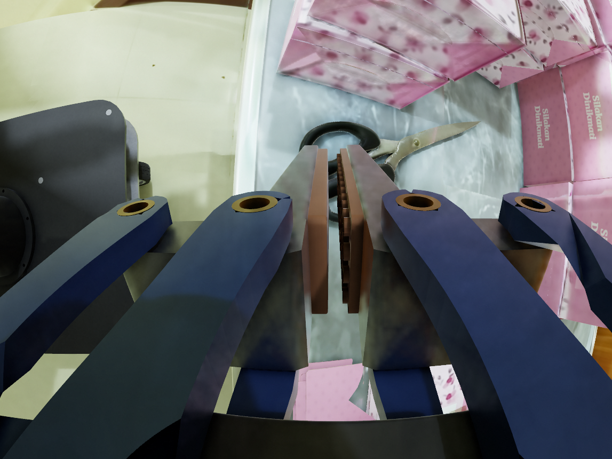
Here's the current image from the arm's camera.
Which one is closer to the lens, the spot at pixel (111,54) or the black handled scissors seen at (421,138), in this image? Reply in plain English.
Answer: Comparing the spot at pixel (111,54) with the black handled scissors seen at (421,138), the nearer to the camera is the black handled scissors seen at (421,138).
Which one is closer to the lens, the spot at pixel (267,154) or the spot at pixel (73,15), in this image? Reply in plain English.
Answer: Comparing the spot at pixel (267,154) with the spot at pixel (73,15), the nearer to the camera is the spot at pixel (267,154).
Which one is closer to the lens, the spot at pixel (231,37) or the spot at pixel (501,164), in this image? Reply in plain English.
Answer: Comparing the spot at pixel (231,37) with the spot at pixel (501,164), the nearer to the camera is the spot at pixel (501,164).
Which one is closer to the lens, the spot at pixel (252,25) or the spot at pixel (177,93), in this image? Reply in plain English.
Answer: Comparing the spot at pixel (252,25) with the spot at pixel (177,93), the nearer to the camera is the spot at pixel (252,25).
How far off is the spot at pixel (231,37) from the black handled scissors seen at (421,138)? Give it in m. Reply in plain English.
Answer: The distance of the black handled scissors seen at (421,138) from the spot at pixel (231,37) is about 0.932 m.
